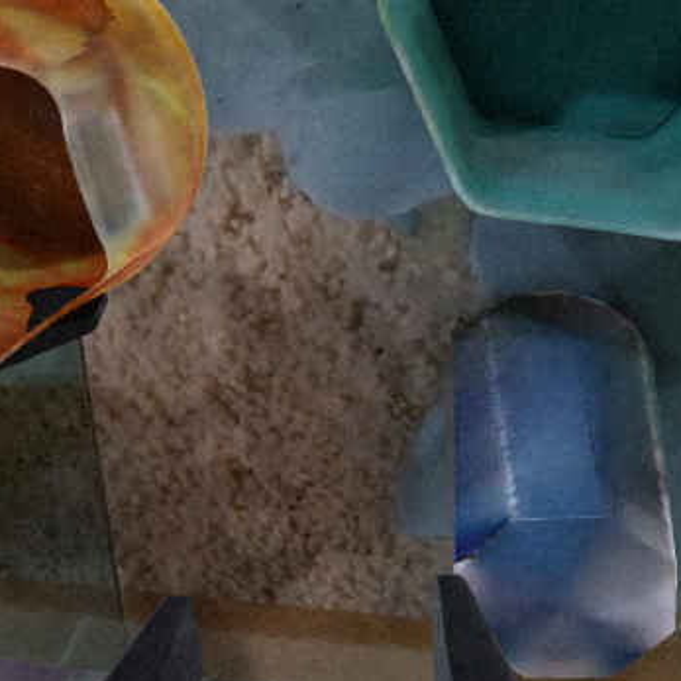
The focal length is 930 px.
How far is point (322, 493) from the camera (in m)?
0.385
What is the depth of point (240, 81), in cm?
30.5
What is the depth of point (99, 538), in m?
0.414
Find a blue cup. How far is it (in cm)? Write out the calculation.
Position in the image: (528, 479)
Opposite edges: (449, 493), (667, 476)
Size in the image = sqrt((667 - 449)^2 + (493 - 476)^2) = 219 px
Physical size: about 6.2 cm
Depth = focal length * physical size / size in the image = 930 * 6.2 / 219 = 26.3 cm
